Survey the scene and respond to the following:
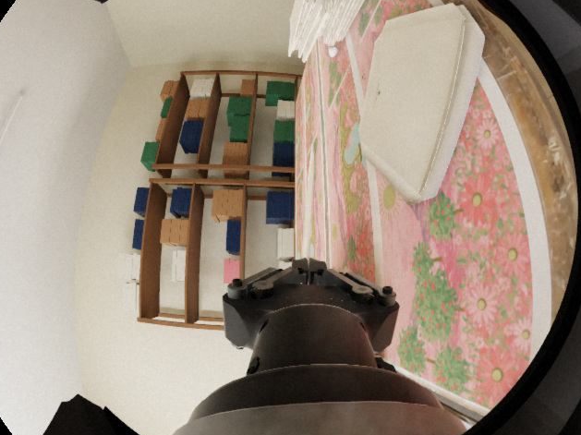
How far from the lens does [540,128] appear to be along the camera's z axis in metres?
0.090

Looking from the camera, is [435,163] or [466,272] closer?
[466,272]

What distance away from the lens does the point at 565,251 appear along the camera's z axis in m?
0.075

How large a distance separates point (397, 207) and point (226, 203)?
1.873 m

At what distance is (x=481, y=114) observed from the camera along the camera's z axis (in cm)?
14.1

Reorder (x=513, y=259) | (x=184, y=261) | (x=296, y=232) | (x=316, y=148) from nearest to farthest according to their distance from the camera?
(x=513, y=259) < (x=316, y=148) < (x=296, y=232) < (x=184, y=261)

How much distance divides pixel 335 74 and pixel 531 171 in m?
0.539

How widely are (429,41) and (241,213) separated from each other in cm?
191.9

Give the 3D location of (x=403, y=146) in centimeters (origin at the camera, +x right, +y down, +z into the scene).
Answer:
(12.7, -8.1, 25.4)

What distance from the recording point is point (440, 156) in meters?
0.195

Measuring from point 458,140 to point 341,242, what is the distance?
12.99 inches

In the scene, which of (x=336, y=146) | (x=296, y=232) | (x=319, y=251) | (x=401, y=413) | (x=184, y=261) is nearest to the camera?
(x=401, y=413)

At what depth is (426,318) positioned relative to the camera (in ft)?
0.670

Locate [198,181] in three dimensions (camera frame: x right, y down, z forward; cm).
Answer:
(-76.8, -29.8, 196.1)

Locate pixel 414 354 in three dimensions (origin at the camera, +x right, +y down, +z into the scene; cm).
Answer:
(12.9, 14.5, 21.2)

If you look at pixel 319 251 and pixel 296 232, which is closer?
pixel 319 251

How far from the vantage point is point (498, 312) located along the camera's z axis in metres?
0.121

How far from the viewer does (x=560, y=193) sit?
8.0 cm

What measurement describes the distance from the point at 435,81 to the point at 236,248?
1.883 meters

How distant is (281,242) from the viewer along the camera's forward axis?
79.28 inches

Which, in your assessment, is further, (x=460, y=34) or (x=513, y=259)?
(x=460, y=34)

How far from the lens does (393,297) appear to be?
4.46 inches

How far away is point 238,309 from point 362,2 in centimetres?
53.4
